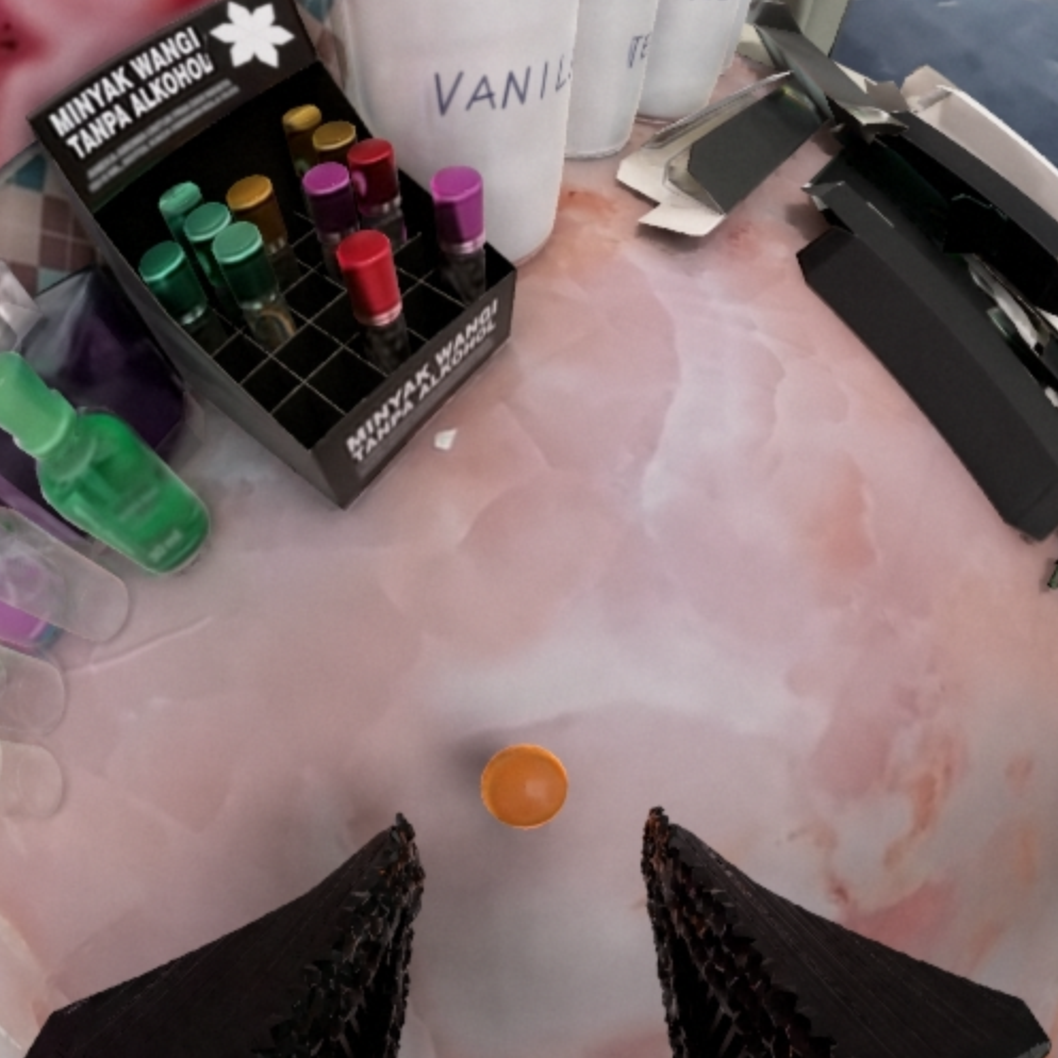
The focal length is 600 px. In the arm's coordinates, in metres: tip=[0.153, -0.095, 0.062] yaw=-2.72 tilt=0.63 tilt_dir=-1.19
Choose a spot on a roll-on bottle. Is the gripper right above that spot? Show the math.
Roll-on bottle: at (497, 797)
Spot straight below the gripper: (521, 811)
Offset right in the picture ~ -0.007 m
Offset up in the picture ~ 0.010 m
Picture right, in the arm's axes = (cos(yaw), sin(yaw)) = (cos(-2.72), sin(-2.72)) = (-0.912, -0.409)
Picture up, in the arm's axes = (-sin(yaw), cos(yaw)) = (0.409, -0.912)
Move = offset right * picture right + offset up * picture up = -0.007 * (-0.912, -0.409) + 0.010 * (0.409, -0.912) = (0.010, -0.006) m
Goal = tip + move = (0.153, -0.095) + (0.010, -0.006) = (0.163, -0.101) m
Length of the move = sqrt(0.010**2 + (-0.006)**2) = 0.012 m
Lined up (within 0.02 m)? 0.012 < 0.02, so yes
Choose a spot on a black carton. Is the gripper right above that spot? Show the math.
Black carton: at (952, 348)
Spot straight below the gripper: (521, 811)
Offset right in the picture ~ 0.214 m
Offset up in the picture ~ 0.187 m
Picture right, in the arm's axes = (cos(yaw), sin(yaw)) = (cos(-2.72), sin(-2.72)) = (-0.912, -0.409)
Picture up, in the arm's axes = (-sin(yaw), cos(yaw)) = (0.409, -0.912)
Move = offset right * picture right + offset up * picture up = 0.214 * (-0.912, -0.409) + 0.187 * (0.409, -0.912) = (-0.119, -0.258) m
Goal = tip + move = (0.153, -0.095) + (-0.119, -0.258) = (0.034, -0.353) m
Length of the move = sqrt((-0.119)**2 + (-0.258)**2) = 0.284 m
Lined up (within 0.02 m)? 0.284 >= 0.02, so no
